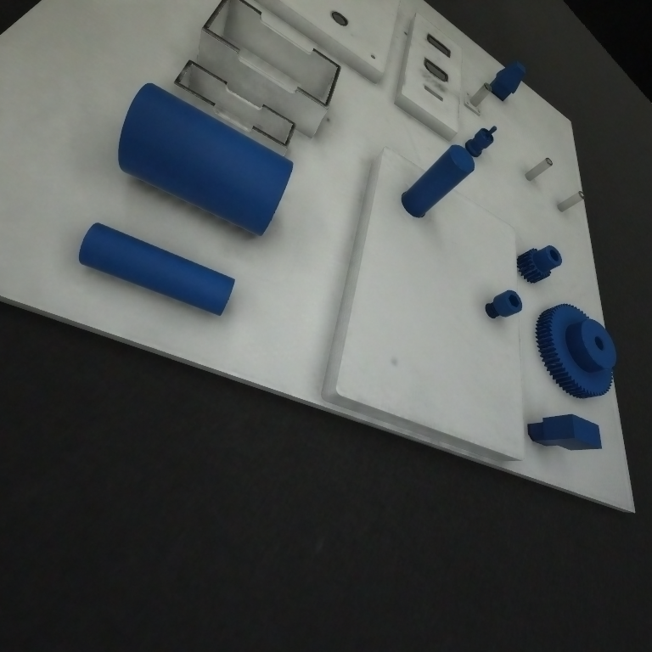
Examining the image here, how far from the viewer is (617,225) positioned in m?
0.376

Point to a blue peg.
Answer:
(463, 165)

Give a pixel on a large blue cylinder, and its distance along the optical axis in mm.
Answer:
[190, 144], 131 mm

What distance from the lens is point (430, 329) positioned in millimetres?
178

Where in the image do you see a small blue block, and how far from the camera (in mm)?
(505, 81), 321 mm

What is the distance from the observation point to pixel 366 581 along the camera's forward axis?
0.474 ft

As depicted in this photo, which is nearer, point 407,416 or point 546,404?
point 407,416

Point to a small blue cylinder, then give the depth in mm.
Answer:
(508, 306), 189 mm

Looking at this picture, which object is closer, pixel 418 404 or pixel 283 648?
pixel 283 648

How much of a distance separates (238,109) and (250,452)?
0.162m

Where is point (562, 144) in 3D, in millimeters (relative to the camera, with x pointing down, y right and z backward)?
(-179, 234, -365)

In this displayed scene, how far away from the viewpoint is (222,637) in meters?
0.118

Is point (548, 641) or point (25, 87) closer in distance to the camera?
point (25, 87)

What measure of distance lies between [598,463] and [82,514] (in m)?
0.264

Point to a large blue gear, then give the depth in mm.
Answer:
(589, 365), 226 mm

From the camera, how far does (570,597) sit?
18.7 cm

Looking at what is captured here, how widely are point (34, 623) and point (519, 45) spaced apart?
601 mm

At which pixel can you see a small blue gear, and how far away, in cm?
[533,259], 24.8 cm

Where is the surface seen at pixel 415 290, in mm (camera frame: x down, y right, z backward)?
(-17, 44, -182)

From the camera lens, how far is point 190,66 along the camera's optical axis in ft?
0.548

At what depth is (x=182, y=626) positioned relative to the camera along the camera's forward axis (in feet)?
0.377

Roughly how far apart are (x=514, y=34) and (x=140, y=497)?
0.576 metres

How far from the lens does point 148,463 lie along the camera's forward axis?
0.411 ft
